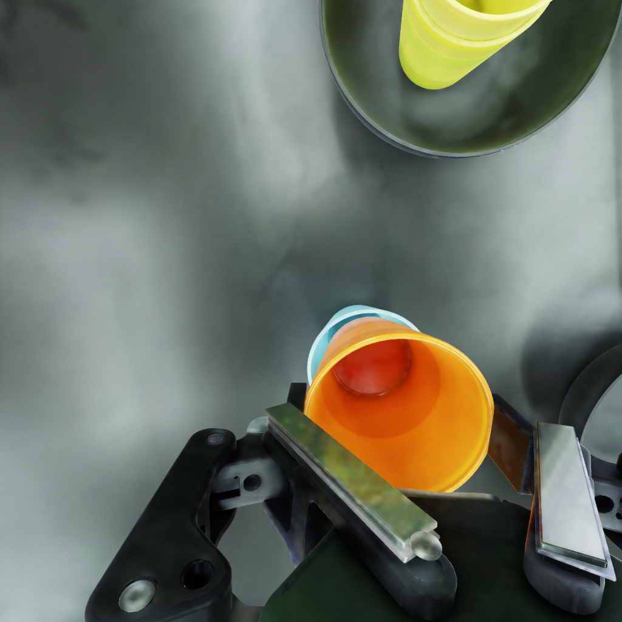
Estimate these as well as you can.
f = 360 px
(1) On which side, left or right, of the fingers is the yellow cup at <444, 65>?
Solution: The answer is right.
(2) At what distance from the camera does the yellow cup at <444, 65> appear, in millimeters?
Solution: Roughly 217 millimeters.
